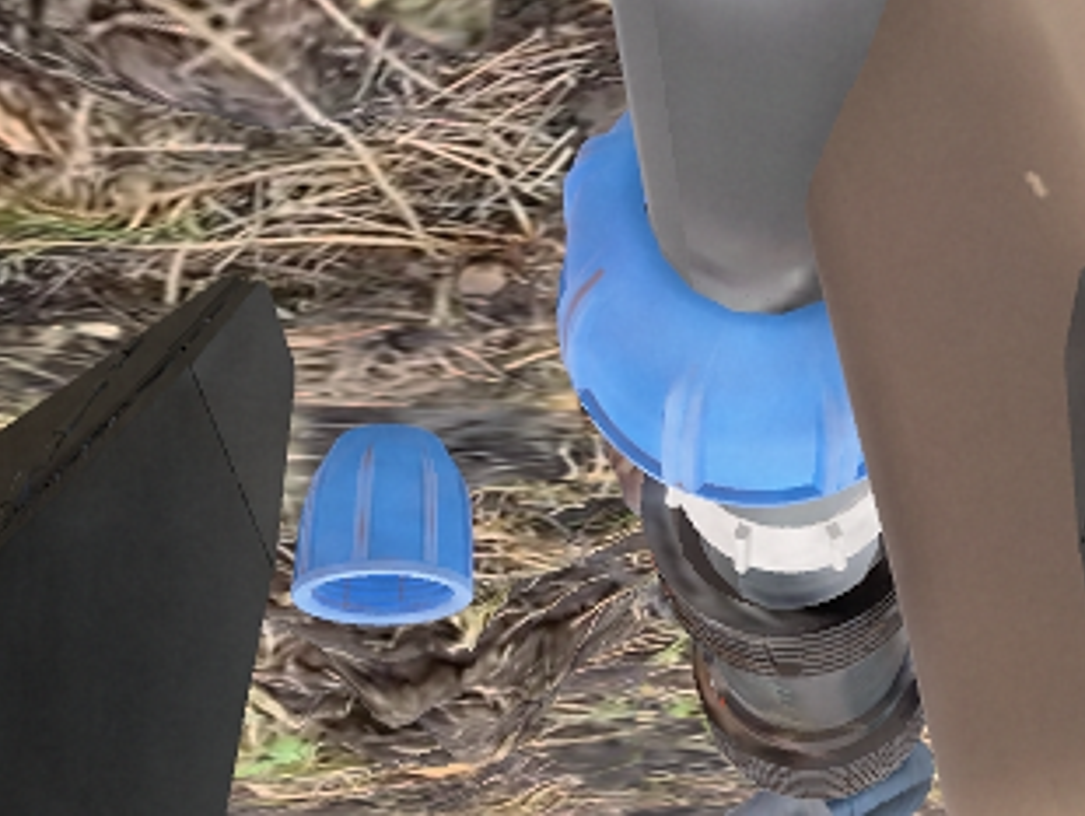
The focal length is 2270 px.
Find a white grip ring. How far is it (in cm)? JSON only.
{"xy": [806, 548], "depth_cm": 31.5}
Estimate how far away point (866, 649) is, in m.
0.346
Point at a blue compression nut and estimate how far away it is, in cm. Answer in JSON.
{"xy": [379, 523], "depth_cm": 66.9}
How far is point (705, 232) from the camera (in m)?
0.240
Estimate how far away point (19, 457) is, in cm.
10.9
